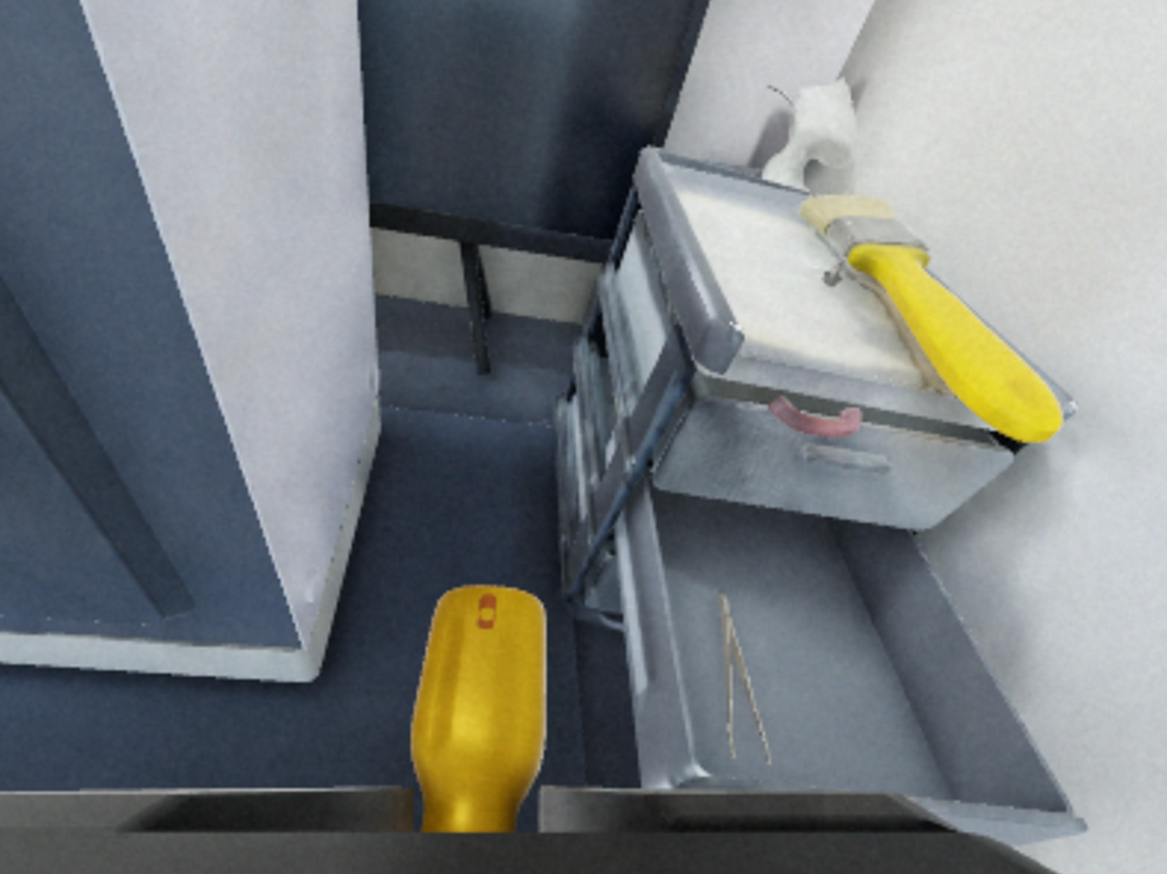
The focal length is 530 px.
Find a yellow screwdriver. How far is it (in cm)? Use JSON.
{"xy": [456, 713], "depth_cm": 9.9}
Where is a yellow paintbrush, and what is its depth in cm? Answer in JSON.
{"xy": [1011, 408], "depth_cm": 14.0}
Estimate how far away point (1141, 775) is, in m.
0.16
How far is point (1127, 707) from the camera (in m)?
0.17
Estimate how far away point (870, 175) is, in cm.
30.4
